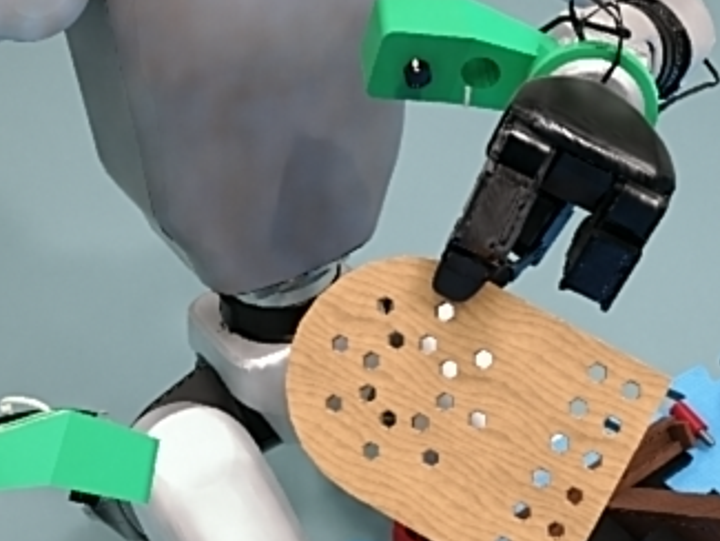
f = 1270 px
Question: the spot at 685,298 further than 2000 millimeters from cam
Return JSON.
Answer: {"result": false}

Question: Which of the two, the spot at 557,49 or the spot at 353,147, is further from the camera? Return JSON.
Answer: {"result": "spot at 353,147"}

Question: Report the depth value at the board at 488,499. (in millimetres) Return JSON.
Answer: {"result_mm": 605}

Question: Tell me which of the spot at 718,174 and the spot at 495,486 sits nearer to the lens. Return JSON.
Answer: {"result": "spot at 495,486"}

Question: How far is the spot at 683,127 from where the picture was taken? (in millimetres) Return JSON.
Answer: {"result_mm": 1769}

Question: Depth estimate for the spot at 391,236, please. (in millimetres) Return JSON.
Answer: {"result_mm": 1599}

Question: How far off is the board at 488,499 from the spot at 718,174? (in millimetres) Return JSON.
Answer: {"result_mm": 1185}

